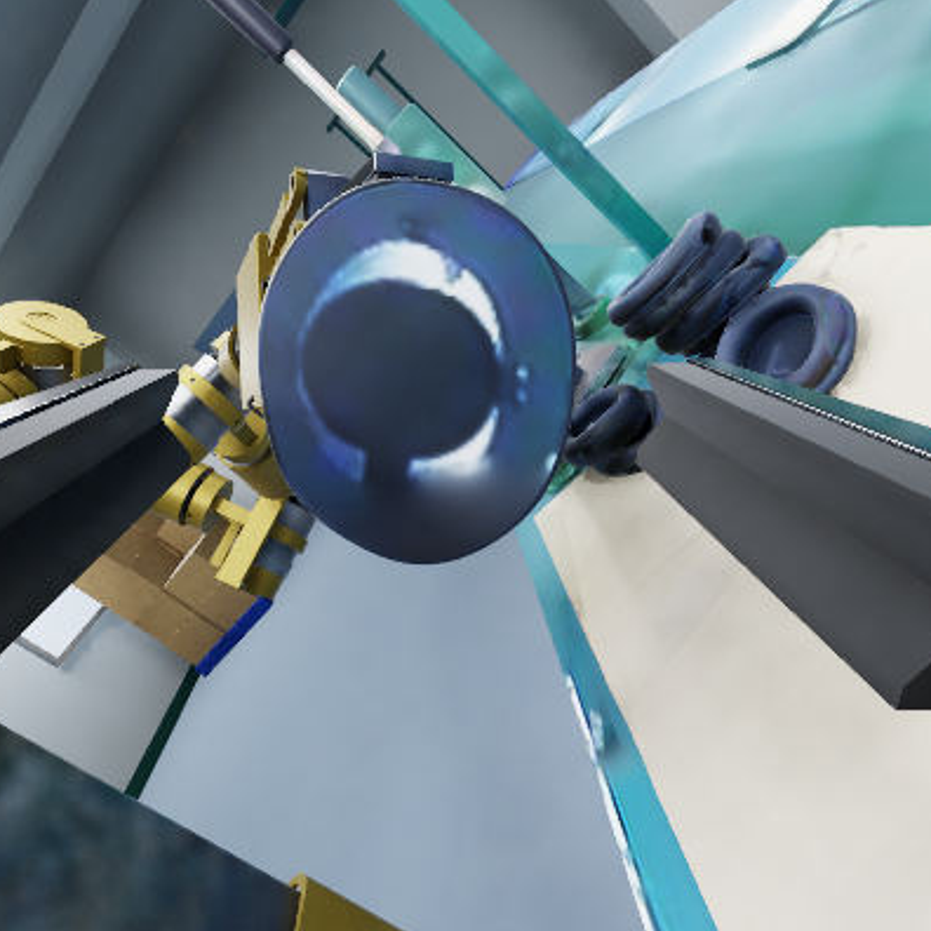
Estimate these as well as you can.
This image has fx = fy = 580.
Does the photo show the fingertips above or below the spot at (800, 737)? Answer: Above
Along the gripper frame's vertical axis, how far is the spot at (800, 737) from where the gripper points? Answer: 16.1 cm down
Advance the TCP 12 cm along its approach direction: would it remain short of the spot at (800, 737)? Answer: No
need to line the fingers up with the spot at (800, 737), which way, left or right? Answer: right
